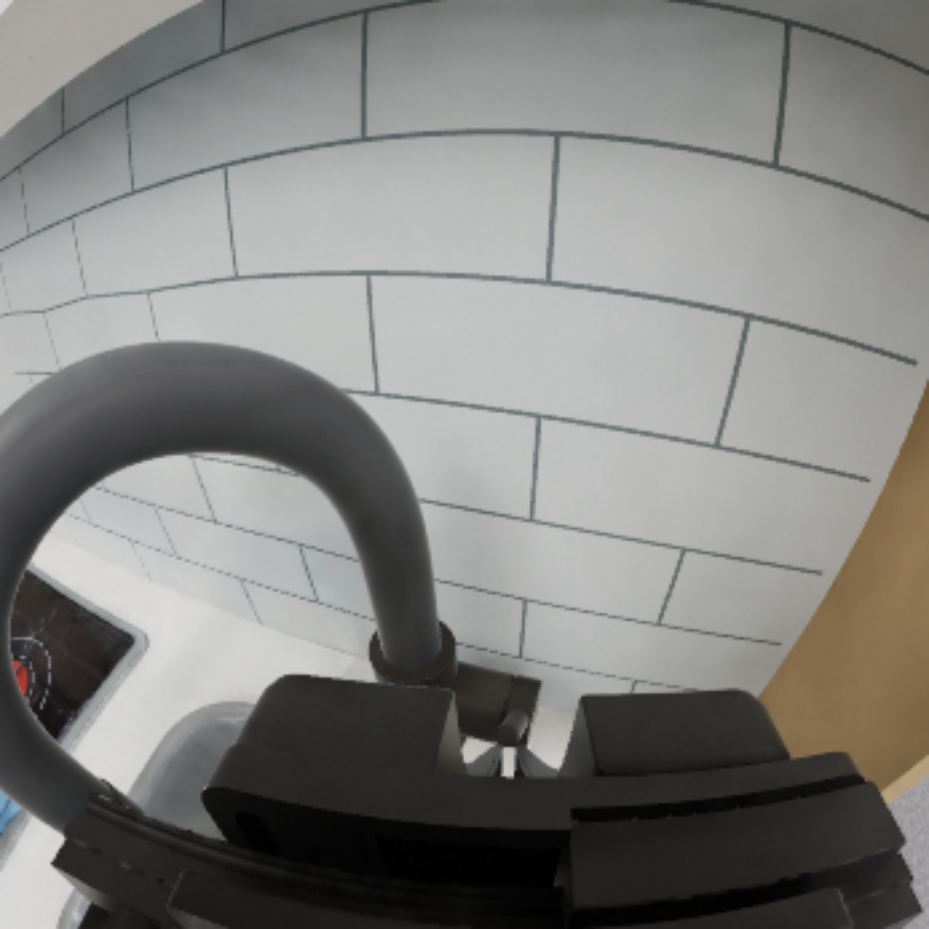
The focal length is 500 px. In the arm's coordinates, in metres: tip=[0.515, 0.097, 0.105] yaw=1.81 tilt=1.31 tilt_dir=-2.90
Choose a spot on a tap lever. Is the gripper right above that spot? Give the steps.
Tap lever: at (526, 700)
Spot straight below the gripper: (505, 808)
Offset right in the picture ~ 0.005 m
Offset up in the picture ~ 0.026 m
Picture right, in the arm's axes = (cos(yaw), sin(yaw)) = (cos(1.81), sin(1.81)) = (-0.237, 0.972)
Picture up, in the arm's axes = (-sin(yaw), cos(yaw)) = (-0.972, -0.237)
Move = offset right * picture right + offset up * picture up = 0.005 * (-0.237, 0.972) + 0.026 * (-0.972, -0.237) = (-0.026, -0.001) m
Target = tip + move = (0.515, 0.097) + (-0.026, -0.001) = (0.489, 0.096) m
Distance to move = sqrt((-0.026)**2 + (-0.001)**2) = 0.026 m
Lined up (within 0.02 m)? 0.026 >= 0.02, so no
